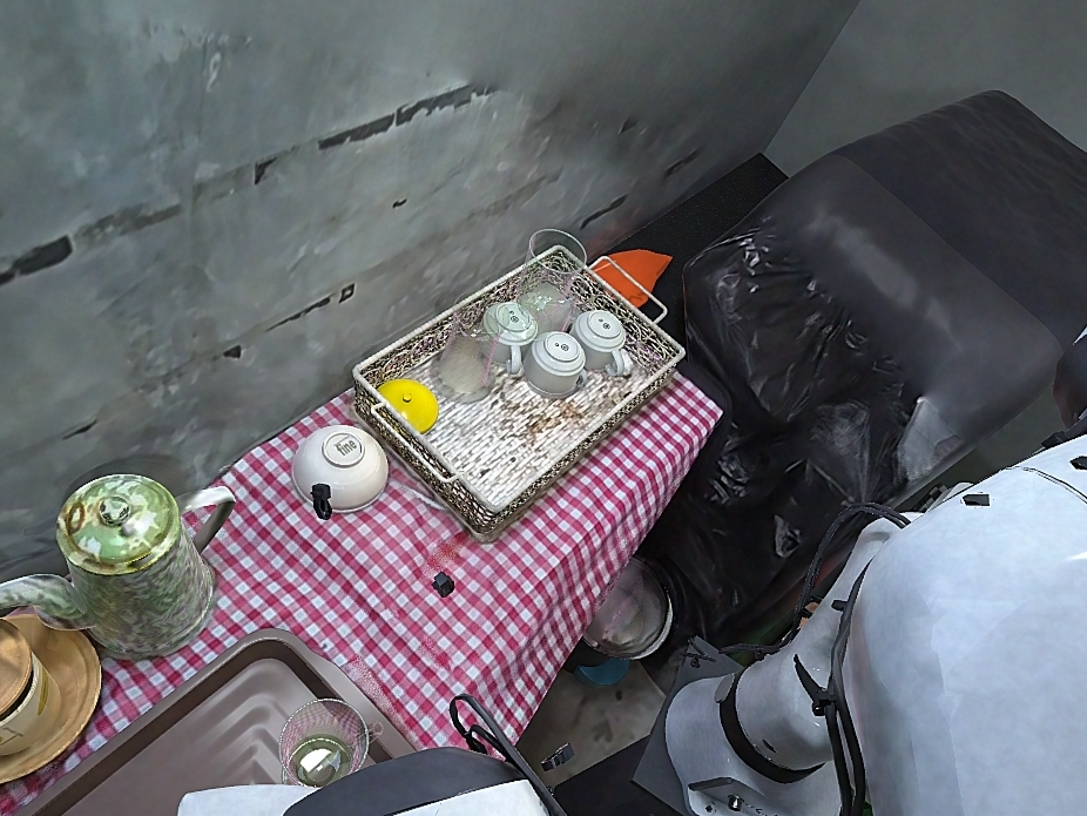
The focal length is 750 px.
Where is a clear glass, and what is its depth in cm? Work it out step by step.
Location: (531, 321)
Edge pixels: (532, 342), (568, 233)
Apparent size = sqrt((568 - 532)^2 + (342 - 233)^2) = 115 px
Physical size: about 15.2 cm
Depth = focal length * physical size / apparent size = 750 * 15.2 / 115 = 99.1 cm
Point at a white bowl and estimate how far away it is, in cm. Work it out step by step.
Location: (351, 458)
Edge pixels: (295, 452), (386, 482)
Apparent size = sqrt((386 - 295)^2 + (482 - 452)^2) = 96 px
Physical size: about 11.0 cm
Depth = focal length * physical size / apparent size = 750 * 11.0 / 96 = 85.9 cm
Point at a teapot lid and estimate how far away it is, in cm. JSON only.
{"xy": [112, 527], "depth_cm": 63.1}
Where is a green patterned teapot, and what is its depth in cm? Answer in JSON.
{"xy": [161, 606], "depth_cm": 70.3}
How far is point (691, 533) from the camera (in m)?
1.387
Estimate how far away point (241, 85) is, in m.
0.522
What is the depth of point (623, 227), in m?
1.399
